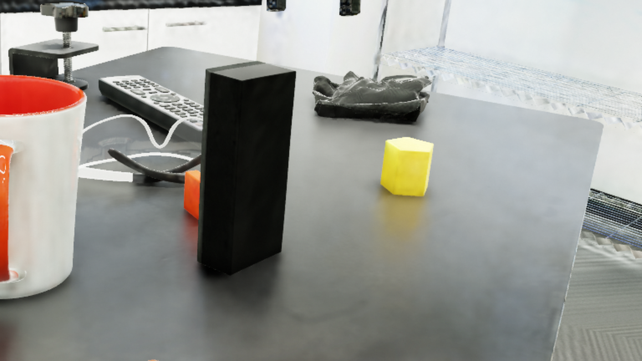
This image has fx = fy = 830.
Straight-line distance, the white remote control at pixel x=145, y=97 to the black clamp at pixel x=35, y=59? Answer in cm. 18
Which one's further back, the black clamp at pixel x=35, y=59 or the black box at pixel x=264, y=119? black clamp
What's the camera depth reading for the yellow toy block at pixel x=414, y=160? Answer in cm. 68
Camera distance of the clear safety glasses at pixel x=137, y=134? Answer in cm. 71
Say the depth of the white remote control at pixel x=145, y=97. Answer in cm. 83
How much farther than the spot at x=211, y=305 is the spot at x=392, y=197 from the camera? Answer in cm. 20
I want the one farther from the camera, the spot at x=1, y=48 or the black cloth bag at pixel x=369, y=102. spot at x=1, y=48
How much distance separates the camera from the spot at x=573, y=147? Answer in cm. 88
